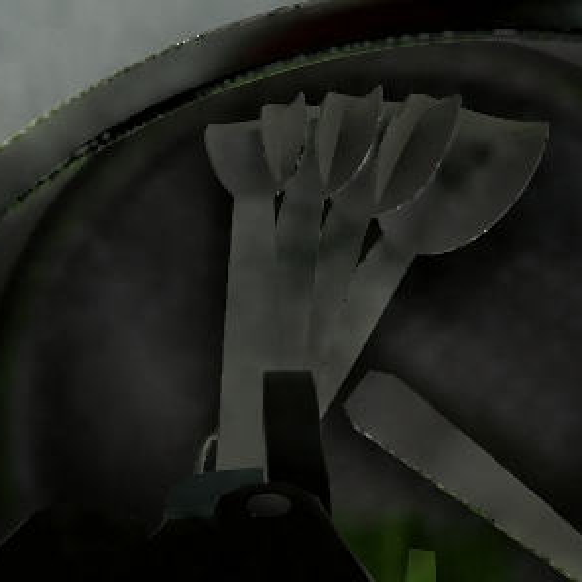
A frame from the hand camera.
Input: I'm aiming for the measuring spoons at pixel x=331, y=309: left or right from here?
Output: left
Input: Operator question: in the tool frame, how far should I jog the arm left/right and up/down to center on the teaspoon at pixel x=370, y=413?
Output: left: 0.5 cm, down: 1.8 cm
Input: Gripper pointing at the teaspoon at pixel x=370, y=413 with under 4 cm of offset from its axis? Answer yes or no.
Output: yes
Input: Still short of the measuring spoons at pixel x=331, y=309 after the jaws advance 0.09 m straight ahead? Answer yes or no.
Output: no
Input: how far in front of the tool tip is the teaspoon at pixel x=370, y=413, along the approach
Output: 4.5 cm
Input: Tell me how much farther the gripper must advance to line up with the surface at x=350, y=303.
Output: 4.8 cm
